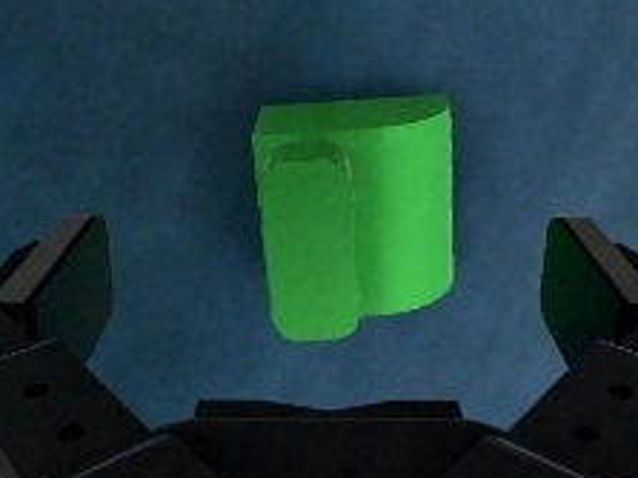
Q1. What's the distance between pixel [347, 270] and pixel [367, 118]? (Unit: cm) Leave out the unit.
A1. 4.8

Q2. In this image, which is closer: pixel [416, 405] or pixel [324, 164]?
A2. pixel [416, 405]

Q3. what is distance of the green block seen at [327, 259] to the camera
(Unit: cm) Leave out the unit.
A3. 22.1

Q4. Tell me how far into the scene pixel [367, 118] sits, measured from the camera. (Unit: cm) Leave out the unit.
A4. 23.3

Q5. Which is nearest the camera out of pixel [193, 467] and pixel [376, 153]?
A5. pixel [193, 467]

